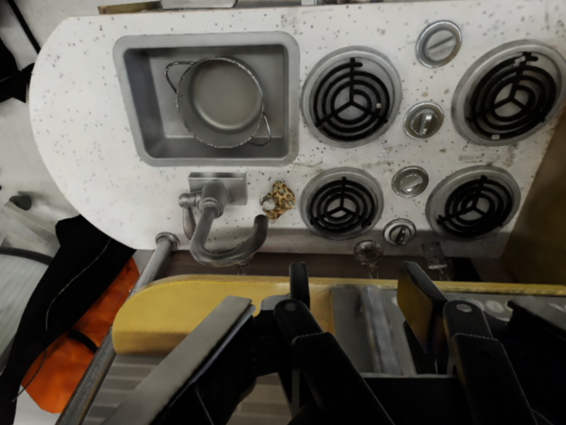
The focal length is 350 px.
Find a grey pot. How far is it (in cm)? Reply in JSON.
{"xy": [235, 114], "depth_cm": 57.7}
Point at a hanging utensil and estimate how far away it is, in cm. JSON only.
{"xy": [368, 253], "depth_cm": 54.7}
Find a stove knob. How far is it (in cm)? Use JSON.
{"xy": [425, 123], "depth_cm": 47.5}
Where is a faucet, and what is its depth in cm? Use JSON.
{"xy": [233, 258], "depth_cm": 41.2}
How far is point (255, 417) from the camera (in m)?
0.377
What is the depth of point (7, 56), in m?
1.025
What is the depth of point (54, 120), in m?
0.543
